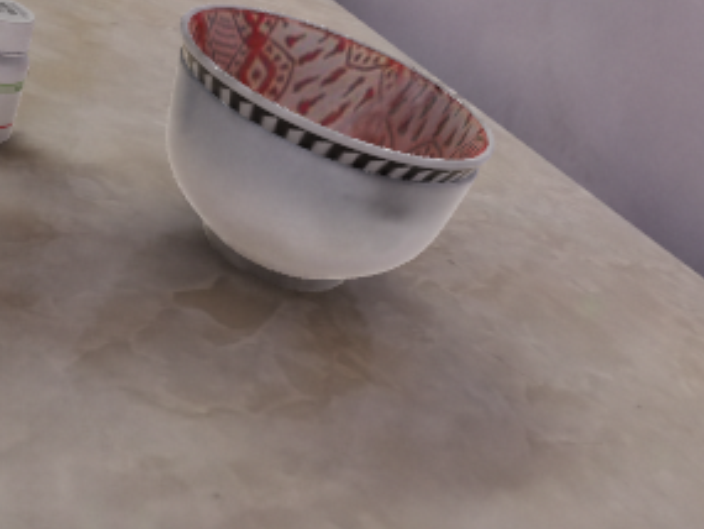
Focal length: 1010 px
The white bowl at <282, 208> — depth? -> 332 mm.
The point at <122, 357> — depth? -> 303 mm.
The point at <161, 327> — depth? -> 324 mm.
The point at <265, 517> — depth? -> 268 mm.
